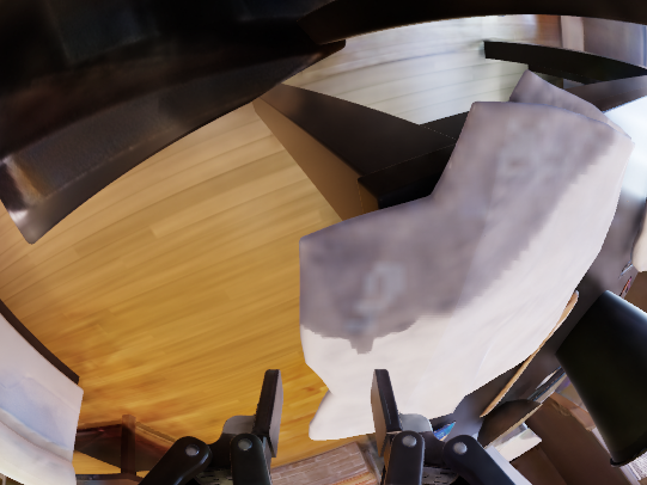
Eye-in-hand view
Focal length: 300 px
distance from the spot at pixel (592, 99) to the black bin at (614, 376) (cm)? 42.5 centimetres
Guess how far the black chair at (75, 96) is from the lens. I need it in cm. 25.6 centimetres
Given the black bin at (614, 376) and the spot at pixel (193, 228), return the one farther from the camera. the spot at pixel (193, 228)
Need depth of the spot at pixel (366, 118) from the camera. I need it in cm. 23.5 centimetres
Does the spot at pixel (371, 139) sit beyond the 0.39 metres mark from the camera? no
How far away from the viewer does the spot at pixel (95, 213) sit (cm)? 73.7 centimetres
